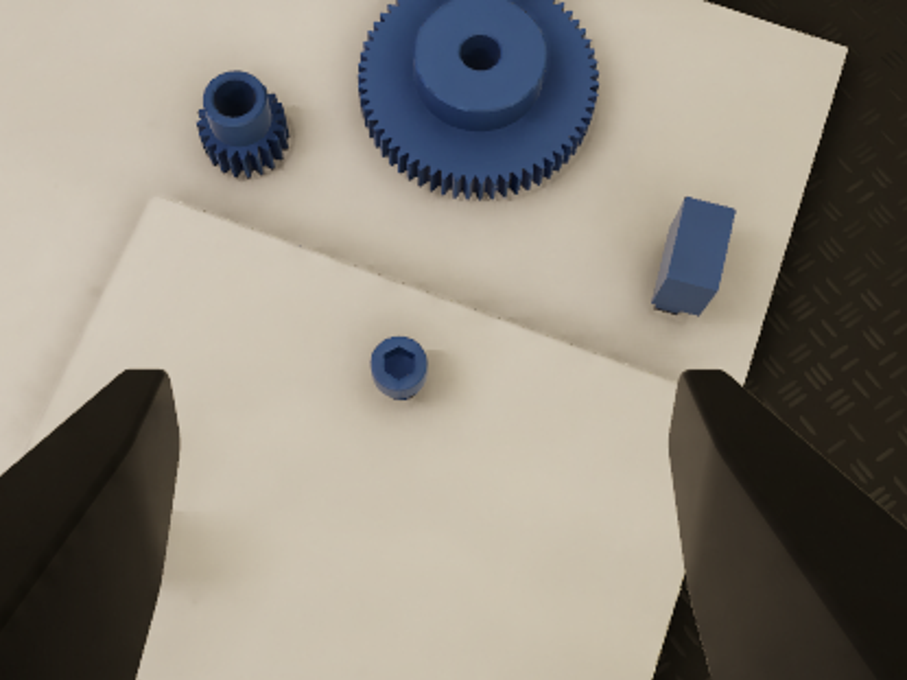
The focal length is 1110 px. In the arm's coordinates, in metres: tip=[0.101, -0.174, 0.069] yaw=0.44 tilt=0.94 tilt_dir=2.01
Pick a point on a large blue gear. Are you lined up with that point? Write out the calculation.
Large blue gear: pixel (460, 132)
Spot straight below the gripper: (424, 561)
Gap right in the picture: about 0.009 m
Gap up in the picture: about 0.108 m
Picture right, in the arm's axes = (cos(yaw), sin(yaw)) = (cos(0.44), sin(0.44)) = (0.905, 0.426)
Picture up, in the arm's axes = (-sin(yaw), cos(yaw)) = (-0.426, 0.905)
Move = gap right * picture right + gap up * picture up = 0.009 * (0.905, 0.426) + 0.108 * (-0.426, 0.905) = (-0.038, 0.102) m
Goal = tip + move = (0.101, -0.174) + (-0.038, 0.102) = (0.063, -0.072) m
Distance to move = sqrt((-0.038)^2 + 0.102^2) = 0.109 m
Lined up (within 0.02 m)? 0.109 >= 0.02, so no
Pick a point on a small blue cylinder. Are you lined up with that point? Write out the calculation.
Small blue cylinder: pixel (396, 359)
Spot straight below the gripper: (424, 561)
Gap right in the picture: about -0.006 m
Gap up in the picture: about 0.044 m
Picture right, in the arm's axes = (cos(yaw), sin(yaw)) = (cos(0.44), sin(0.44)) = (0.905, 0.426)
Picture up, in the arm's axes = (-sin(yaw), cos(yaw)) = (-0.426, 0.905)
Move = gap right * picture right + gap up * picture up = -0.006 * (0.905, 0.426) + 0.044 * (-0.426, 0.905) = (-0.024, 0.037) m
Goal = tip + move = (0.101, -0.174) + (-0.024, 0.037) = (0.077, -0.137) m
Distance to move = sqrt((-0.024)^2 + 0.037^2) = 0.044 m
Lined up (within 0.02 m)? 0.044 >= 0.02, so no
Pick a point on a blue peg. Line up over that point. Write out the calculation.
Blue peg: pixel (682, 261)
Spot straight below the gripper: (424, 561)
Gap right in the picture: about 0.059 m
Gap up in the picture: about 0.066 m
Picture right, in the arm's axes = (cos(yaw), sin(yaw)) = (cos(0.44), sin(0.44)) = (0.905, 0.426)
Picture up, in the arm's axes = (-sin(yaw), cos(yaw)) = (-0.426, 0.905)
Move = gap right * picture right + gap up * picture up = 0.059 * (0.905, 0.426) + 0.066 * (-0.426, 0.905) = (0.025, 0.085) m
Goal = tip + move = (0.101, -0.174) + (0.025, 0.085) = (0.126, -0.089) m
Distance to move = sqrt(0.025^2 + 0.085^2) = 0.089 m
Already lined up (within 0.02 m)? 0.089 >= 0.02, so no
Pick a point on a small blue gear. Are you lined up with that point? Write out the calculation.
Small blue gear: pixel (237, 110)
Spot straight below the gripper: (424, 561)
Gap right in the picture: about -0.048 m
Gap up in the picture: about 0.116 m
Picture right, in the arm's axes = (cos(yaw), sin(yaw)) = (cos(0.44), sin(0.44)) = (0.905, 0.426)
Picture up, in the arm's axes = (-sin(yaw), cos(yaw)) = (-0.426, 0.905)
Move = gap right * picture right + gap up * picture up = -0.048 * (0.905, 0.426) + 0.116 * (-0.426, 0.905) = (-0.093, 0.085) m
Goal = tip + move = (0.101, -0.174) + (-0.093, 0.085) = (0.008, -0.089) m
Distance to move = sqrt((-0.093)^2 + 0.085^2) = 0.126 m
Lined up (within 0.02 m)? 0.126 >= 0.02, so no
